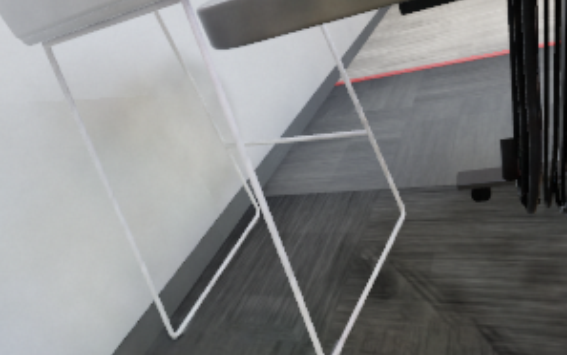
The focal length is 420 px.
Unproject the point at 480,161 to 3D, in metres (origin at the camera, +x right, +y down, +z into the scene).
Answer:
(0.641, -0.042, 1.285)

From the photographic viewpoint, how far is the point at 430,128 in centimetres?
157.3

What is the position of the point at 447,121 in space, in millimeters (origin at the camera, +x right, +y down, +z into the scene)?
(649, -205, 1575)

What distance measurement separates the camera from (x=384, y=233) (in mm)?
1162

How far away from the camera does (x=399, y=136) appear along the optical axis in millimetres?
1609

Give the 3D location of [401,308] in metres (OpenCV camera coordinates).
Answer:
(0.283, 0.312, 0.923)

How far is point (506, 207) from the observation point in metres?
1.070

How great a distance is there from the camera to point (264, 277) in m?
1.196

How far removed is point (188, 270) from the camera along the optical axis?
1278 millimetres

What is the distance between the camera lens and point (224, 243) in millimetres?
1424

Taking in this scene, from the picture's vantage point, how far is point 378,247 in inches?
44.27

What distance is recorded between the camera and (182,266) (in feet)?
4.135
